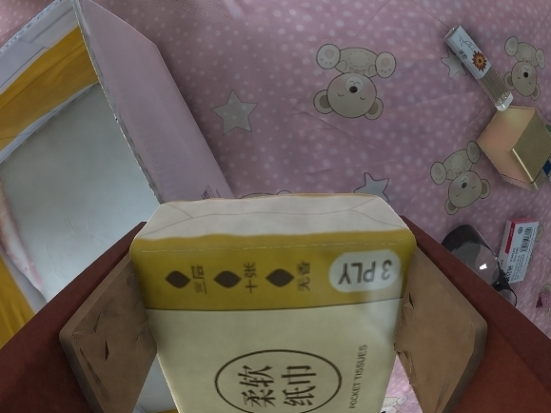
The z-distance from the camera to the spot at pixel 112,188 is 8.8 inches.
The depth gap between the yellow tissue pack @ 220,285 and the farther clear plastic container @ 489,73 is 5.9 inches.
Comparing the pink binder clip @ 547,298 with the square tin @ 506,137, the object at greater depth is the pink binder clip.
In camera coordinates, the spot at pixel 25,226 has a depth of 8.9 inches.
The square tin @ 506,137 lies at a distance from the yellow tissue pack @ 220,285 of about 9.8 inches.
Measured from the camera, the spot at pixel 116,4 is 7.2 inches away.
